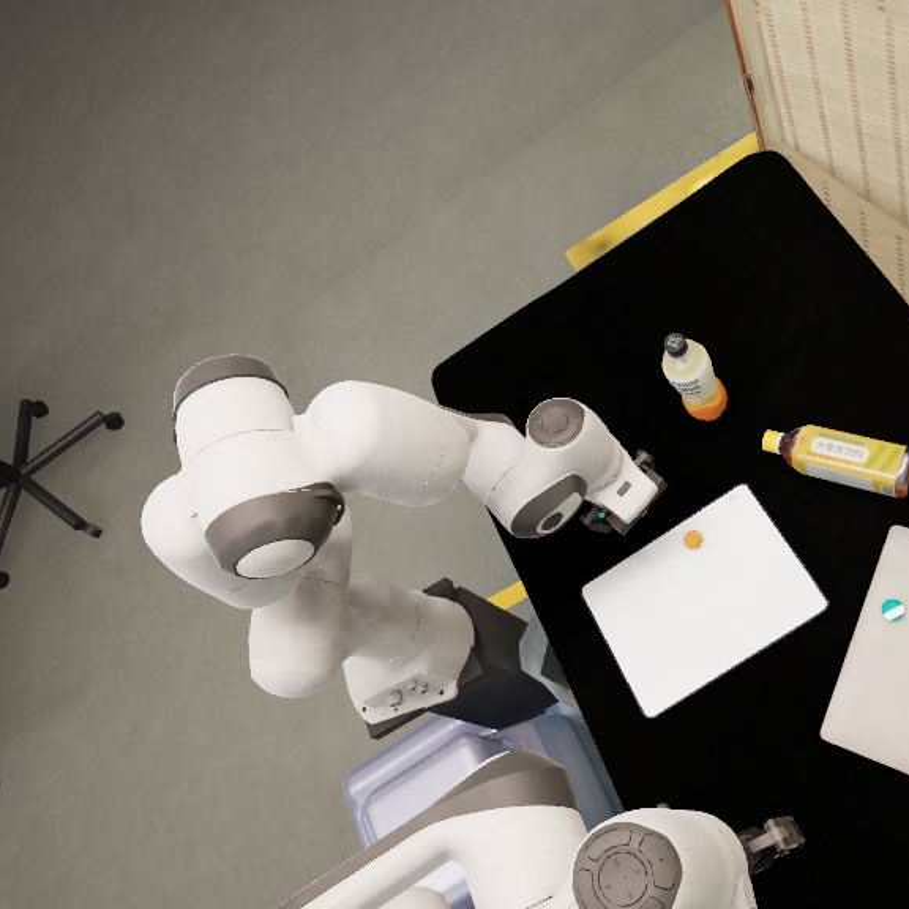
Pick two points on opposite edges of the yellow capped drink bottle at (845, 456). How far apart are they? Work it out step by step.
True size ≈ 7.0 cm
Opposite edges: (839, 482), (852, 434)
Size in the image = √((852 - 839)² + (482 - 434)²) = 50 px
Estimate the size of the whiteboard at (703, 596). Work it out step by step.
True size ≈ 29.9 cm
Opposite edges: (612, 655), (788, 543)
Size in the image = √((788 - 612)² + (655 - 543)²) = 209 px
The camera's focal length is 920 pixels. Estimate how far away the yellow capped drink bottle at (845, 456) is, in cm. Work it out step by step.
Depth = focal length · true size / size in the image = 920 · 7.0 / 50 = 128.8 cm
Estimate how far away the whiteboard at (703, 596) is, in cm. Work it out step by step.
Depth = focal length · true size / size in the image = 920 · 29.9 / 209 = 131.6 cm
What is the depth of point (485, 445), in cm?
115.4
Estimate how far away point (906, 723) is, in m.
1.155
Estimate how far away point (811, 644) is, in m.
1.243
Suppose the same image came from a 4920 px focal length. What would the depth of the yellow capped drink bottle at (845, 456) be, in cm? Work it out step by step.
Depth = focal length · true size / size in the image = 4920 · 7.0 / 50 = 688.8 cm
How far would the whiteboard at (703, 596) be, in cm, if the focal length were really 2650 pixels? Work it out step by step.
Depth = focal length · true size / size in the image = 2650 · 29.9 / 209 = 379.1 cm
